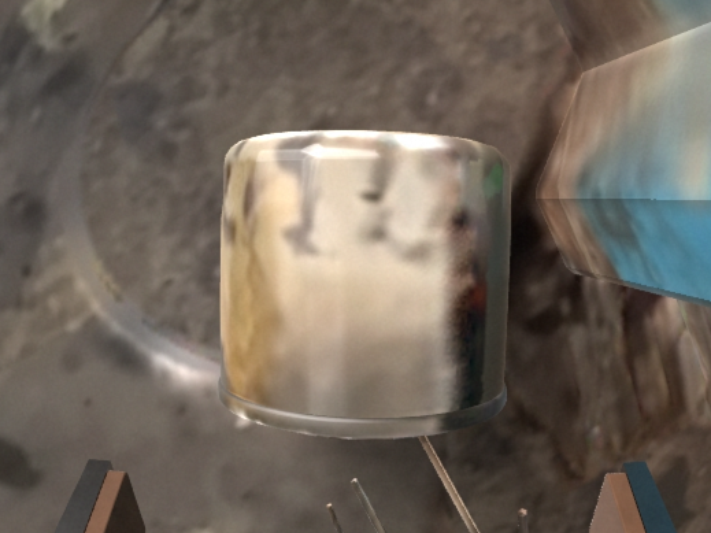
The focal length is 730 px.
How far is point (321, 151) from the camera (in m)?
0.135
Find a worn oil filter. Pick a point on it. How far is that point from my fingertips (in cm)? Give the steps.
Where the fingertips would meet: at (365, 510), depth ≈ 10.9 cm
Worn oil filter: at (343, 251), depth ≈ 13.5 cm
Forward = object depth - fingertip depth = 13.5 - 10.9 = 2.6 cm
Right of the fingertips ≈ -0.5 cm
Down from the fingertips ≈ -4.0 cm
Straight-line distance = √(forward² + right² + down²) = √(2.6² + (-0.5)² + (-4.0)²) = 4.8 cm
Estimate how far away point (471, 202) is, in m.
0.142
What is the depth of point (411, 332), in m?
0.137
